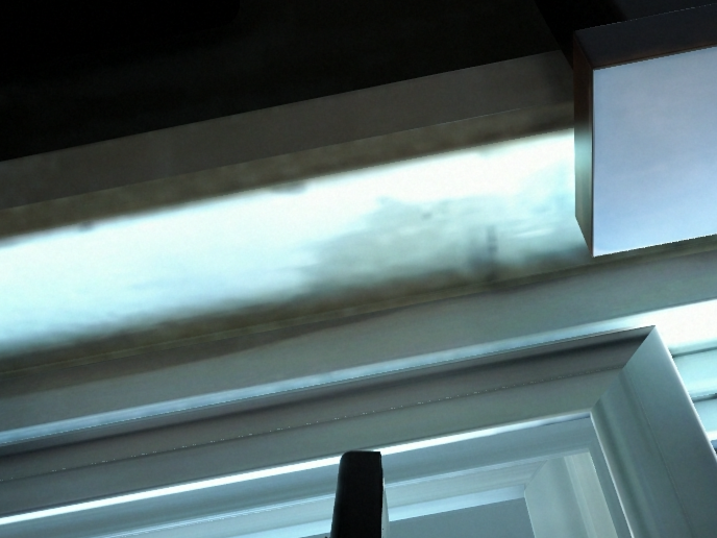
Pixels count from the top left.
1. Relative to the TCP, is pixel [675, 499] off to the right?
Yep.
2. Does pixel [589, 165] lie left or right of the jaws?
right
3. my fingertips and pixel [579, 368], less than 2.7 inches apart?
Nope.
4. Ignoring left-right and up-down, how far ahead of the fingers along the gripper's axis is pixel [675, 499]? (in inches) A rough figure will do. Leave out the unit.
4
5. From the camera, how far is pixel [589, 165]? (in inches) A rough figure will do. Leave out the unit.
10
